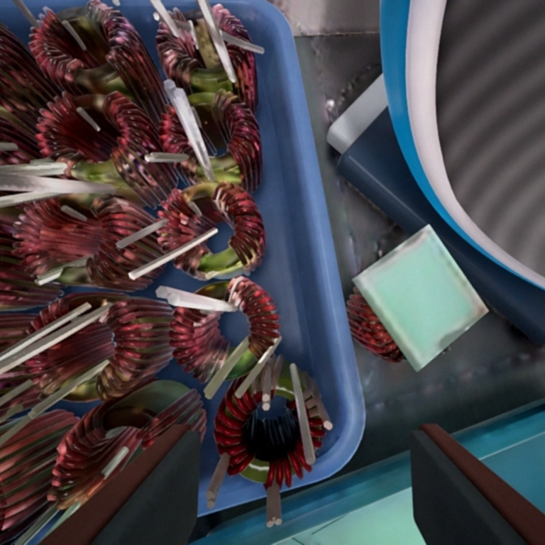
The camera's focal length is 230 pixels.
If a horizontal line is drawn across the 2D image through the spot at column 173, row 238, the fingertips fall below it.
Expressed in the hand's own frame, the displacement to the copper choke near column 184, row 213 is 2 inches to the left, 3 inches up and 1 inch forward.
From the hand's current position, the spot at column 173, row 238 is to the left.
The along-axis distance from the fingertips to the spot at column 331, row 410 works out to 2 inches.
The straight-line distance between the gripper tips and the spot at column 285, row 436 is 2 inches.
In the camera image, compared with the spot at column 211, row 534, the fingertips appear higher.
